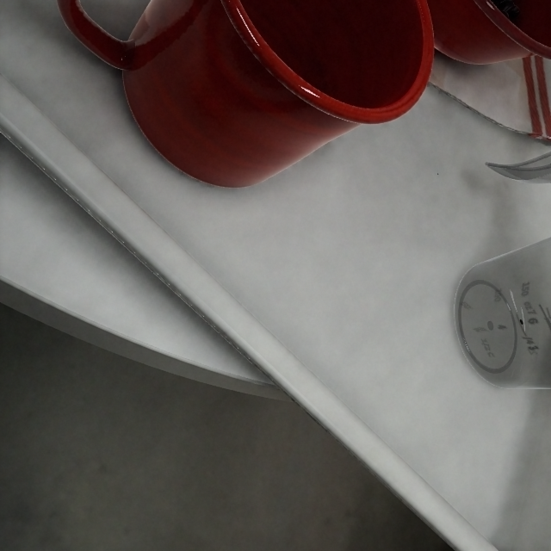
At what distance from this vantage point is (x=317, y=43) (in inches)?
9.35

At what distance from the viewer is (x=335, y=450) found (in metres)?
1.15

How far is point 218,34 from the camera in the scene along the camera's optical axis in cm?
16.1

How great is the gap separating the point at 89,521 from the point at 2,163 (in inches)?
31.63

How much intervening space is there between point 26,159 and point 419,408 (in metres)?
0.20

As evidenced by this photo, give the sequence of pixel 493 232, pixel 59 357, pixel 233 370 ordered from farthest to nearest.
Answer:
pixel 59 357, pixel 493 232, pixel 233 370

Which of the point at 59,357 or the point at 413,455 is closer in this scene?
the point at 413,455

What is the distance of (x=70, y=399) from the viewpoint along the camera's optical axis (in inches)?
34.66

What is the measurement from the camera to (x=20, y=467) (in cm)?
82.1

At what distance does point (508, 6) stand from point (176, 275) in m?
0.30

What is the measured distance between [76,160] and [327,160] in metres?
0.13

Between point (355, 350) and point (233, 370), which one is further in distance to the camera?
point (355, 350)

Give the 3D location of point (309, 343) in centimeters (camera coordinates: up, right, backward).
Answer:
(-2.9, 1.4, -24.0)

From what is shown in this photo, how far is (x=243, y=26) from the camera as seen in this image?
5.88 inches

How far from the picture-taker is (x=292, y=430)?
1101 millimetres

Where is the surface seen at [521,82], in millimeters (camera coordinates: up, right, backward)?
(131, 166, -387)

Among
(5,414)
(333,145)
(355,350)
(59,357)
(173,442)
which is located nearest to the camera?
(355,350)

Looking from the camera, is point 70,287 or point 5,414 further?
point 5,414

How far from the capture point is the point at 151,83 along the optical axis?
0.640 feet

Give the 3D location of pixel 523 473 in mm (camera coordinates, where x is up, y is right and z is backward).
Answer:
(-102, 127, -295)

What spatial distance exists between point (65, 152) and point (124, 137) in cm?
4.3

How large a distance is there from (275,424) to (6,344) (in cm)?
49.5

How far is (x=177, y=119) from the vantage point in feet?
0.64
